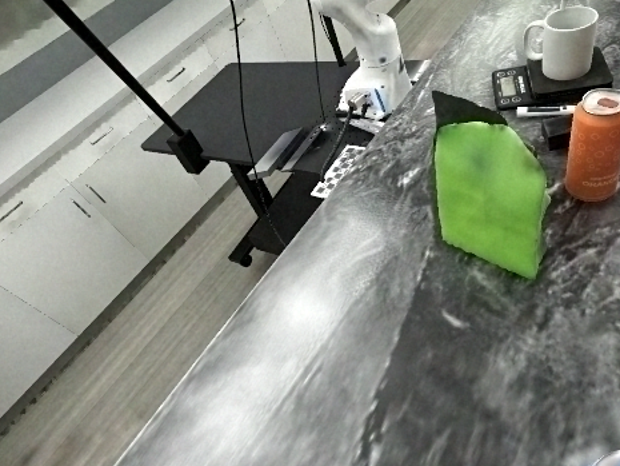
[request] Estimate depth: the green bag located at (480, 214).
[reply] ~55.9 centimeters
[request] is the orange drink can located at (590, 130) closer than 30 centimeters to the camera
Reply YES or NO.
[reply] NO
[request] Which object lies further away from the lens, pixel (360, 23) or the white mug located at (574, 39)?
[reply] pixel (360, 23)
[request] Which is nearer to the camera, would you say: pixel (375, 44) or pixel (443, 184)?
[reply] pixel (443, 184)
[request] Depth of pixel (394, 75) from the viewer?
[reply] ~110.9 centimeters
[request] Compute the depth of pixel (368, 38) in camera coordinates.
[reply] ~103.3 centimeters
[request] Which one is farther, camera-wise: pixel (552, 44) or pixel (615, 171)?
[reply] pixel (552, 44)
